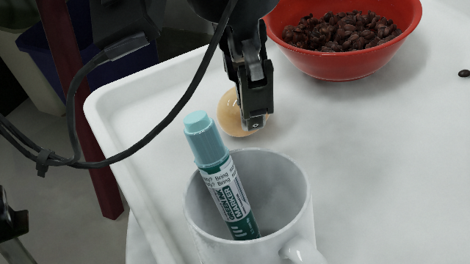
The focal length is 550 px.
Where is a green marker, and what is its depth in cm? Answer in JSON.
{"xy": [236, 220], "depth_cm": 36.7}
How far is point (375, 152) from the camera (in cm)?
48.5
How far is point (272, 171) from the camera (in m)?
0.378
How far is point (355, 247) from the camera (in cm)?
41.3
